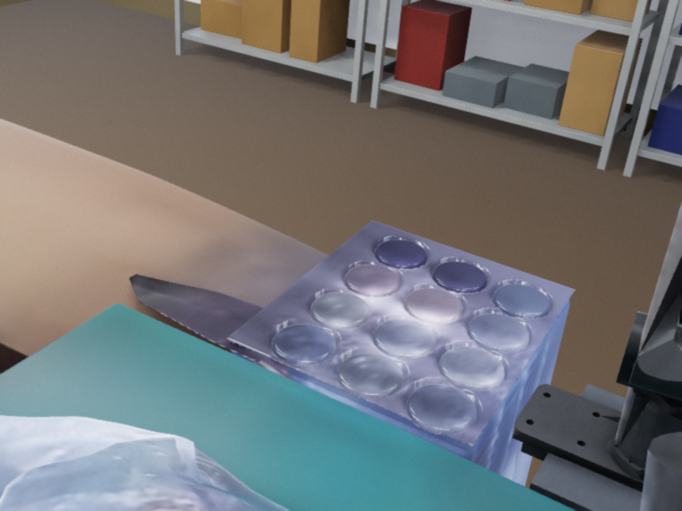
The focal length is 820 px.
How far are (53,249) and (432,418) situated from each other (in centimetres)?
49.4

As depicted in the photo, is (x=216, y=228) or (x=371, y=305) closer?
(x=371, y=305)

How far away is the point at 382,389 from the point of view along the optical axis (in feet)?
2.394

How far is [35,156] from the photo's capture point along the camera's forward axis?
116.4cm

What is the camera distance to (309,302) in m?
0.846

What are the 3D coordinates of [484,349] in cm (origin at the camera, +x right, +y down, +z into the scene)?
(13.9, 9.1, 79.7)

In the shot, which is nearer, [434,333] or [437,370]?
[437,370]

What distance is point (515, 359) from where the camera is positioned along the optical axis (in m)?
0.781

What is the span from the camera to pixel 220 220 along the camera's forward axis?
1.073 m

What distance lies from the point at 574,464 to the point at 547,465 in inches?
0.83

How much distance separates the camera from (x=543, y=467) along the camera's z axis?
1.962 ft

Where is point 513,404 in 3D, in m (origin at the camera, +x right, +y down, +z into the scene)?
(0.165, 0.142, 0.786)

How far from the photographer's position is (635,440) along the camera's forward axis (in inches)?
22.64

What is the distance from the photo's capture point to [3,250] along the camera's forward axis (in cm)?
91.8

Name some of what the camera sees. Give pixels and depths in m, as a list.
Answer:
- disc (488, 326): 0.825 m
- plastic bag (19, 444): 0.509 m

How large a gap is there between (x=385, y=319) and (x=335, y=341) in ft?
0.209

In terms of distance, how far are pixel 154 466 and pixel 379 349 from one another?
1.096ft

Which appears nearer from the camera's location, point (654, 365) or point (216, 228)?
point (654, 365)
